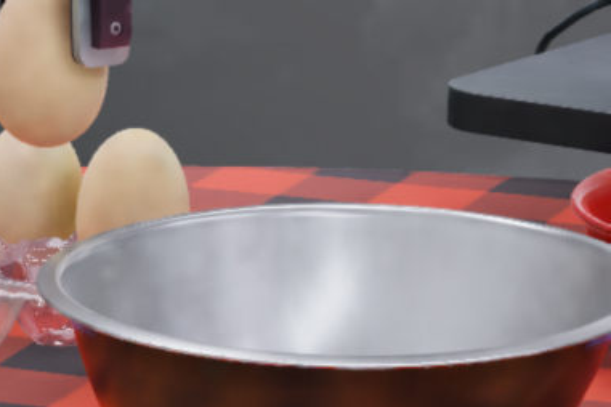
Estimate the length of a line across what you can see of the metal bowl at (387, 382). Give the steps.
Actual size: about 16.0 cm
Edges: (86, 371), (597, 371)
Size in pixels = 597 - 86 = 511 px
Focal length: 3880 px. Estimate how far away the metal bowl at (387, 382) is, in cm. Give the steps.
Depth = focal length * actual size / size in pixels = 3880 * 16.0 / 511 = 121.5 cm
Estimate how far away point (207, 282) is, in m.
1.331
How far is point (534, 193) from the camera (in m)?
1.671
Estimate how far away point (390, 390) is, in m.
1.173
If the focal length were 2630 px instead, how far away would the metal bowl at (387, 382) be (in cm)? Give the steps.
Depth = focal length * actual size / size in pixels = 2630 * 16.0 / 511 = 82.3 cm
